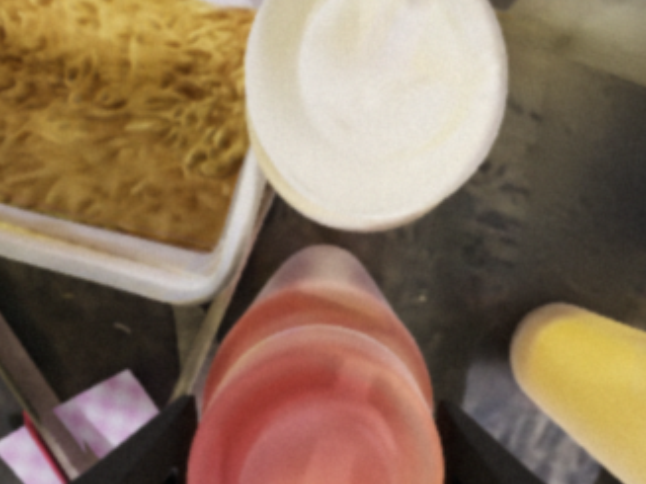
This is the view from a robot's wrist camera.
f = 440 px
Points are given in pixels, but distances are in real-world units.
[INFO] point-to-point distance the point at column 481, row 81–the point at column 105, row 202: 212 mm
[INFO] the point at column 105, row 202 range from camera: 237 mm
[INFO] the point at column 481, row 81 vs the point at column 137, row 125 nearer camera: the point at column 481, row 81
